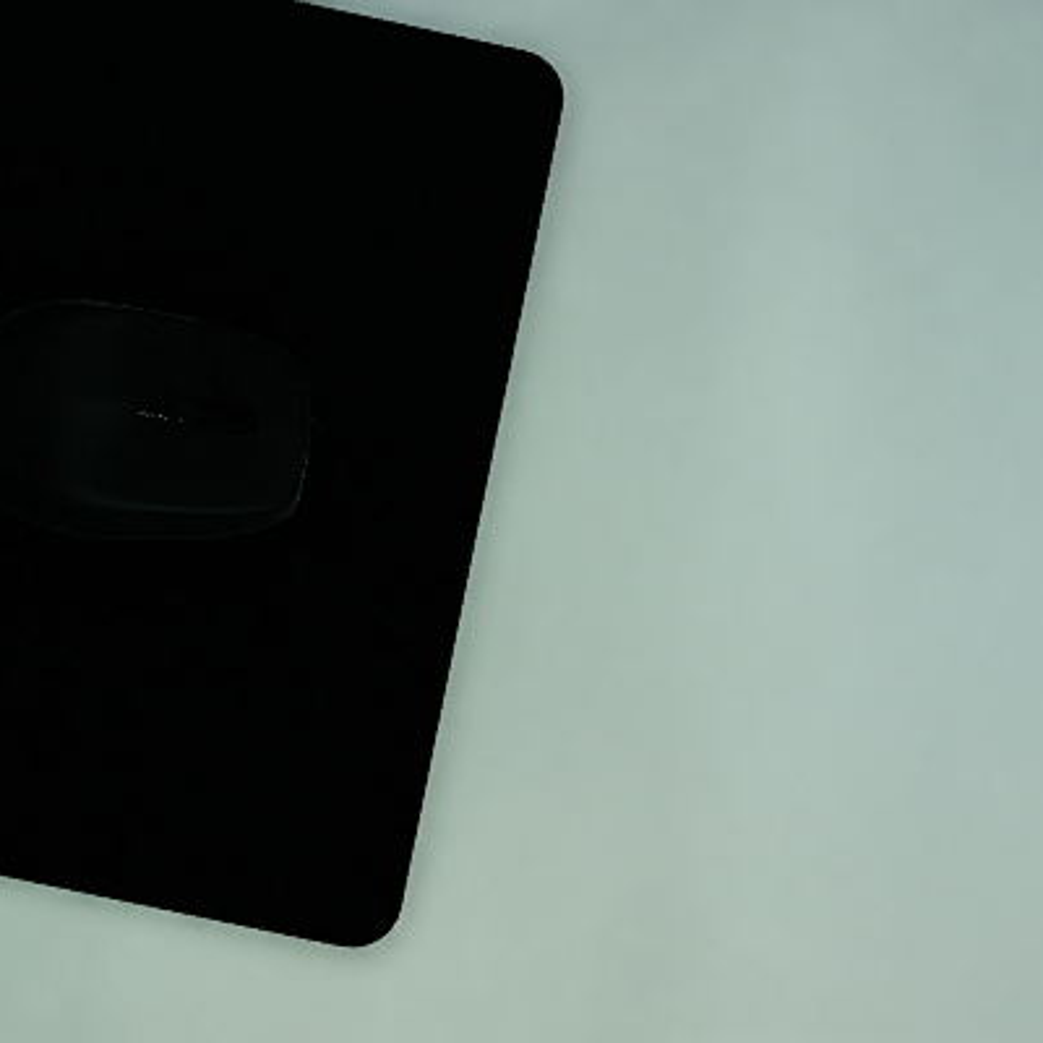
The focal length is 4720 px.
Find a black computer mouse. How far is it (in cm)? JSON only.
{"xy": [14, 402], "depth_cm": 125.8}
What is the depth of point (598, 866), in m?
1.282
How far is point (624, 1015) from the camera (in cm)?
127.4
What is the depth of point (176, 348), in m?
1.268
